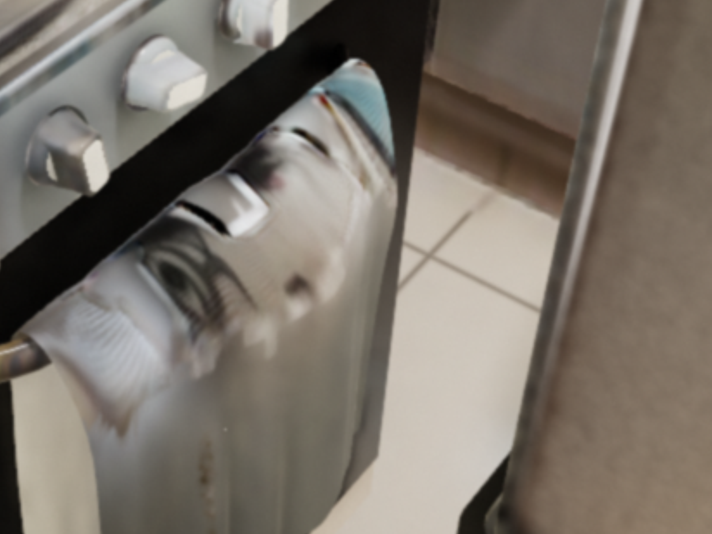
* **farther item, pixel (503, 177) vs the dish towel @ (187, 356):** pixel (503, 177)
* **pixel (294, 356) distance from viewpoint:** 82 cm
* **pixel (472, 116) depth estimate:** 175 cm
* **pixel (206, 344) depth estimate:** 75 cm
